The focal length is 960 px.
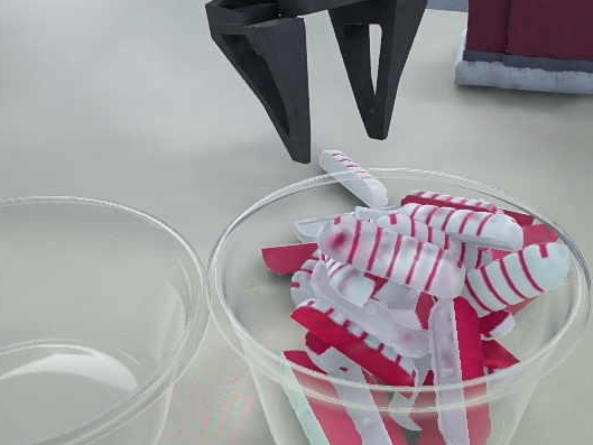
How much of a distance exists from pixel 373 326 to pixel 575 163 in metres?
0.215

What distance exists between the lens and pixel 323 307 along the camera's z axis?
1.149 feet

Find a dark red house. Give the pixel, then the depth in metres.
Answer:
(567, 0), 0.552 metres

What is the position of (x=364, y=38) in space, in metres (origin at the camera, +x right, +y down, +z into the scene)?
(0.036, -0.096, 0.508)

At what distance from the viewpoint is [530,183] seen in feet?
1.642

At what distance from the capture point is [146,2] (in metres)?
0.723

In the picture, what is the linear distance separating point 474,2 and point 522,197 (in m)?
0.138

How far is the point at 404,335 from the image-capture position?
0.350 metres

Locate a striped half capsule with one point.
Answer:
[378,352]

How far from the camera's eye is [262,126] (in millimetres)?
559

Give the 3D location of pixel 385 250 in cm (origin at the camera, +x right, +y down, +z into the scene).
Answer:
(3.0, 1.0, 32.9)

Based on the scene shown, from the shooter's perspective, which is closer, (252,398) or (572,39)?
(252,398)

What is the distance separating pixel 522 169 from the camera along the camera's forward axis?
1.679ft

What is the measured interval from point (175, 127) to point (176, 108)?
0.079ft

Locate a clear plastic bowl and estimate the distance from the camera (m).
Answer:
(22,327), 0.406 m

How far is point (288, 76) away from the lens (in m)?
0.443

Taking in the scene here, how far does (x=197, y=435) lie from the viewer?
0.360 metres

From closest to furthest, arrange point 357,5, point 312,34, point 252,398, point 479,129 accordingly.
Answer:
point 252,398, point 357,5, point 479,129, point 312,34

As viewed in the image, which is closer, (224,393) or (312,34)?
(224,393)

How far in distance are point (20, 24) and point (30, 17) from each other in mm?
13
